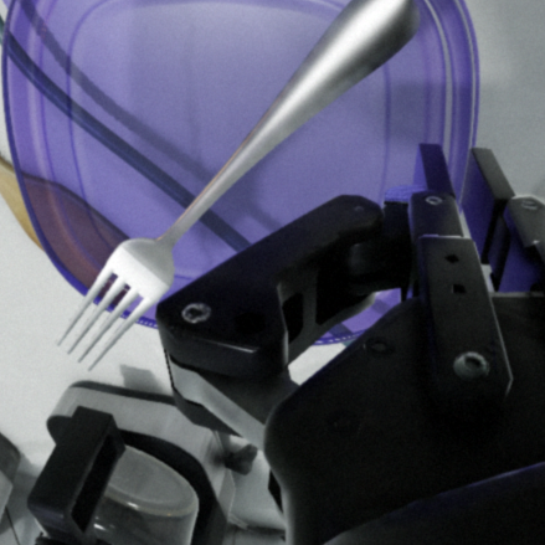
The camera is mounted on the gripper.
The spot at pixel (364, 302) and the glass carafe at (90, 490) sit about 288 mm from each other.
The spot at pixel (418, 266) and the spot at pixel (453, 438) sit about 37 mm from each other.
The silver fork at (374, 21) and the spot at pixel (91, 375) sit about 368 mm from each other.
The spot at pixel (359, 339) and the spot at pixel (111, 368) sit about 348 mm from each other.
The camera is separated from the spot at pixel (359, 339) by 86 mm.
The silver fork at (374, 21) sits 131 mm from the camera.
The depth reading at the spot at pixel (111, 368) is 396 mm.
